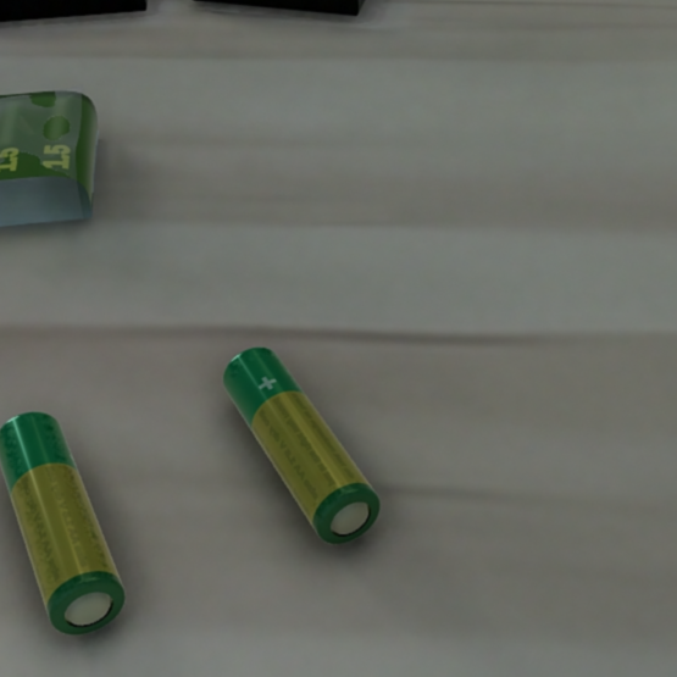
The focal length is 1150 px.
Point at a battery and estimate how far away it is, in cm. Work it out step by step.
Pixel: (327, 501)
Edges: (273, 463), (326, 425)
Size in pixels = √((326 - 273)² + (463 - 425)²) = 65 px
Actual size ≈ 1.3 cm
Depth = focal length × actual size / size in pixels = 1150 × 1.3 / 65 = 23.0 cm
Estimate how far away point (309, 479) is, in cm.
22.0
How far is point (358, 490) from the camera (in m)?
0.216
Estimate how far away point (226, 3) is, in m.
0.419
